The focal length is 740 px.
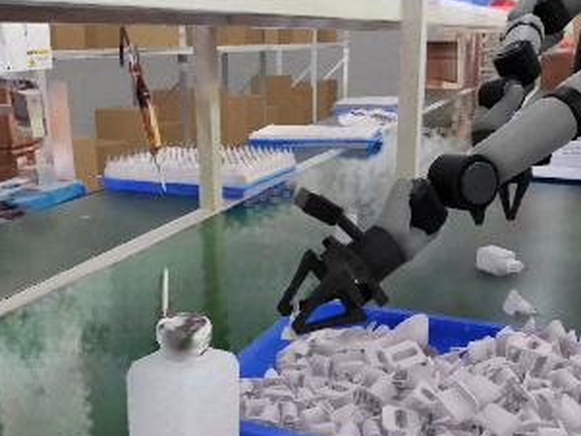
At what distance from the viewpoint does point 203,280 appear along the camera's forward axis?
1.177 m

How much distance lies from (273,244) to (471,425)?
0.785m

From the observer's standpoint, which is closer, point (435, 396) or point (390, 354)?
point (435, 396)

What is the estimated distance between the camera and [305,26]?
1977 mm

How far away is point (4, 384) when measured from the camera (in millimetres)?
814

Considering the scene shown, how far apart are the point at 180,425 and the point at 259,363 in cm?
29.2

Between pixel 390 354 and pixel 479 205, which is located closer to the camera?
pixel 390 354

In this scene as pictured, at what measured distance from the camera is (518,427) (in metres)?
0.604

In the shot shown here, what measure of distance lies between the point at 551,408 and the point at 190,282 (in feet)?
2.169

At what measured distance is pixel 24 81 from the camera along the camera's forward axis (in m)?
1.906

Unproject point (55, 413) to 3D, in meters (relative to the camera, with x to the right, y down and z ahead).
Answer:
(-0.245, 0.204, 0.747)

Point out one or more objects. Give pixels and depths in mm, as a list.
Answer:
- beige post (406, 141): 1464 mm

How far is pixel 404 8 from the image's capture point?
1.413 m

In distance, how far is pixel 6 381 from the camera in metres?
0.823

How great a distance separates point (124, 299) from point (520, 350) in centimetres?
61.2

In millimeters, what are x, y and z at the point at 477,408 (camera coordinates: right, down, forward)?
(158, 162, 618)

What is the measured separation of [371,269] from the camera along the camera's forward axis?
2.626 ft
